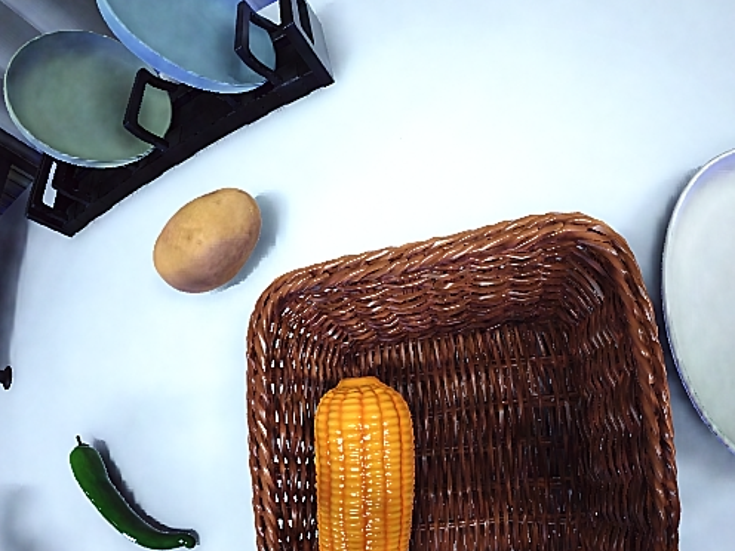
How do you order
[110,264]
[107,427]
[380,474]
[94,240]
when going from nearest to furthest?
[380,474]
[107,427]
[110,264]
[94,240]

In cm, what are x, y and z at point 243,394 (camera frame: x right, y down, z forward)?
(-8.7, 8.3, 27.6)

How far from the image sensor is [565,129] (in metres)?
0.253

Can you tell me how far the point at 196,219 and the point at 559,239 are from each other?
0.220 metres

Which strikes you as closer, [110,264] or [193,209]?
[193,209]

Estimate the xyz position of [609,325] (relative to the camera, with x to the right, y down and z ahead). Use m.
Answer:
(0.107, 0.021, 0.162)

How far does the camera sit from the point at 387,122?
1.016 ft

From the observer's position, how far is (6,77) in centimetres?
25.1

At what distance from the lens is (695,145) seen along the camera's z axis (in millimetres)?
213

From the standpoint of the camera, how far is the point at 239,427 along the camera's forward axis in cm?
26.9

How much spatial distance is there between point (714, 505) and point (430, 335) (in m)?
0.196

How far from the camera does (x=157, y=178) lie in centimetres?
40.6

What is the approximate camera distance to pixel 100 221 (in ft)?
1.412

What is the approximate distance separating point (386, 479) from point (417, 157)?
21.2cm

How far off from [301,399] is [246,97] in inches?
10.97

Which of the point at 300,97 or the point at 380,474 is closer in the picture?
the point at 380,474

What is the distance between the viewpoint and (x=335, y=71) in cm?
35.4

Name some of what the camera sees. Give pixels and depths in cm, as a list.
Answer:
- black dish rack (196, 131): 36.6 cm
- brown potato (209, 243): 26.1 cm
- green vegetable (105, 504): 25.9 cm
- orange yellow corn (372, 508): 16.1 cm
- light blue plate (190, 30): 31.5 cm
